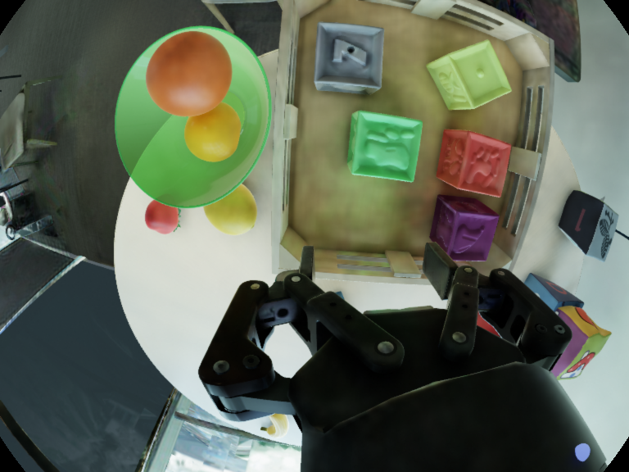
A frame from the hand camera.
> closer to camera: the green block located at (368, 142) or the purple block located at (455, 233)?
the green block
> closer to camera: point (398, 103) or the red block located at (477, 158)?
the red block located at (477, 158)
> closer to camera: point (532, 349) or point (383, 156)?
point (532, 349)
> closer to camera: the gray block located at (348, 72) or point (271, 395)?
point (271, 395)
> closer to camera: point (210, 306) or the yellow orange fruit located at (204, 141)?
the yellow orange fruit located at (204, 141)
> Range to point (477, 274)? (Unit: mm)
110 mm
